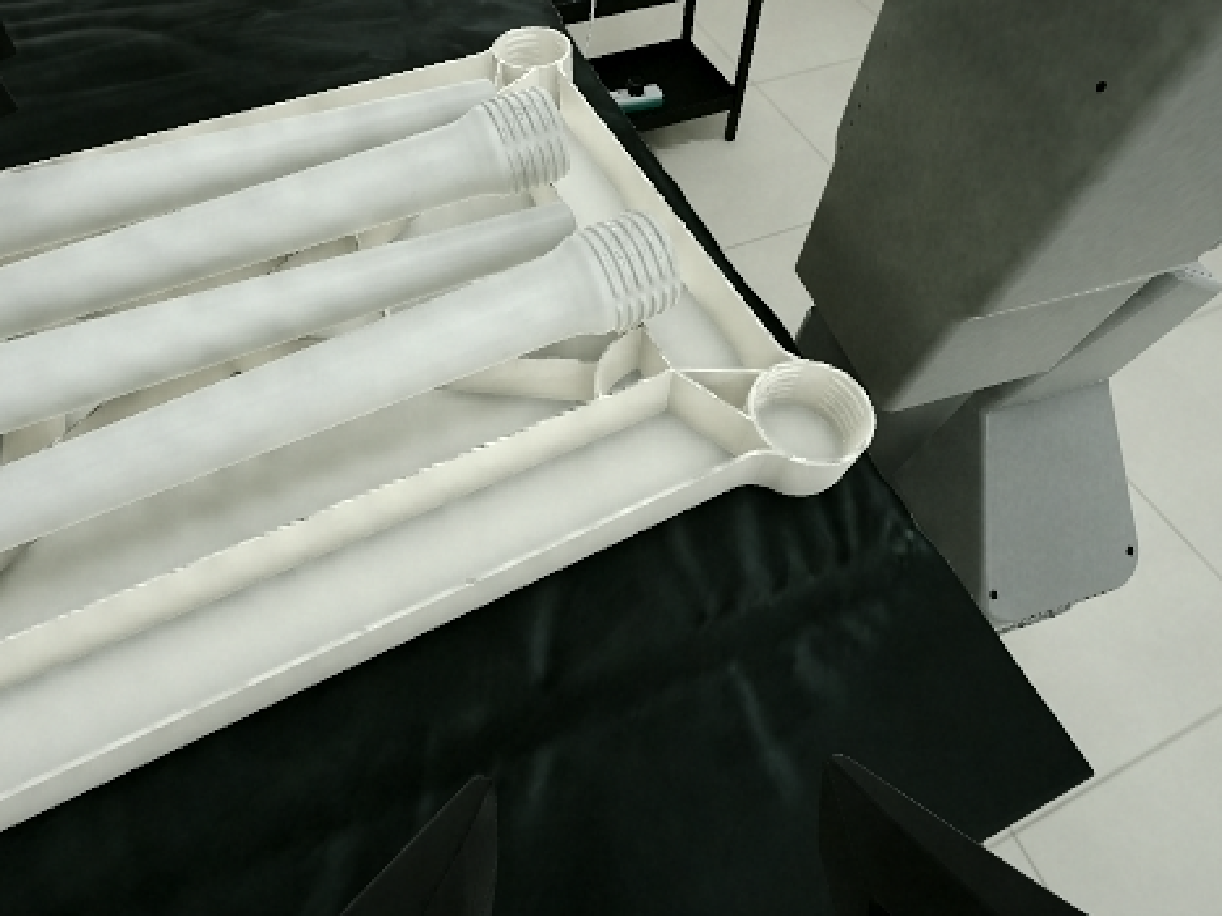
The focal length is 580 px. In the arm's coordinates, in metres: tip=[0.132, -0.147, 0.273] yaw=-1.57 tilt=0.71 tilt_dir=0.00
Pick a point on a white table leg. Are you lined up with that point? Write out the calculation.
White table leg: at (480, 153)
Going straight down, the gripper lands at: (624, 778)
Gap right in the picture: about -0.079 m
Gap up in the picture: about 0.293 m
Picture right, in the arm's axes = (cos(yaw), sin(yaw)) = (cos(-1.57), sin(-1.57)) = (0.001, -1.000)
Picture up, in the arm's axes = (-sin(yaw), cos(yaw)) = (1.000, 0.001)
Move = gap right * picture right + gap up * picture up = -0.079 * (0.001, -1.000) + 0.293 * (1.000, 0.001) = (0.293, 0.079) m
New position = tip + move = (0.132, -0.147) + (0.293, 0.079) = (0.425, -0.068) m
Length of the move = sqrt(0.293^2 + 0.079^2) = 0.303 m
Lined up (within 0.02 m)? 0.303 >= 0.02, so no
